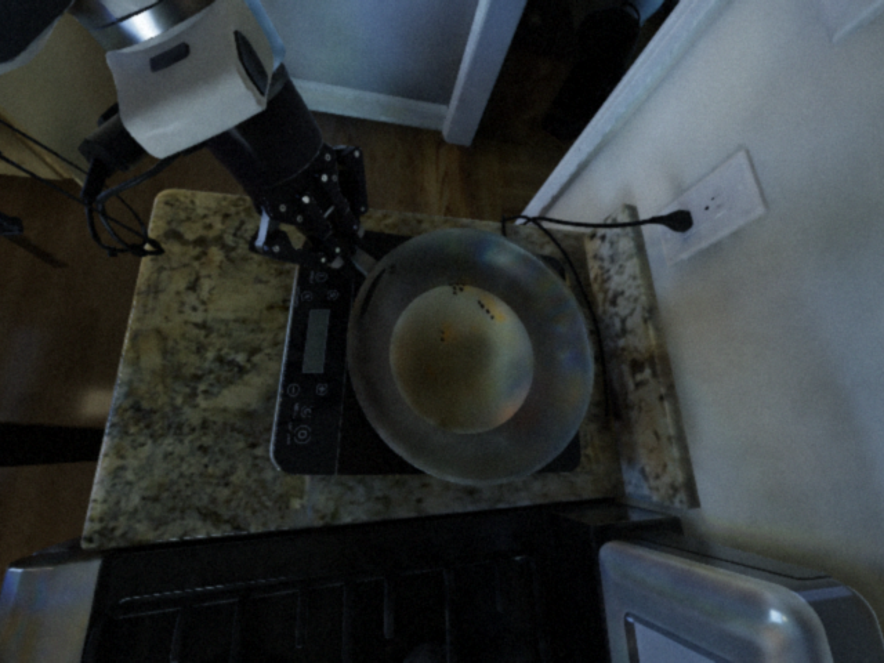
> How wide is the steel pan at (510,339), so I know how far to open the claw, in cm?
27.0 cm
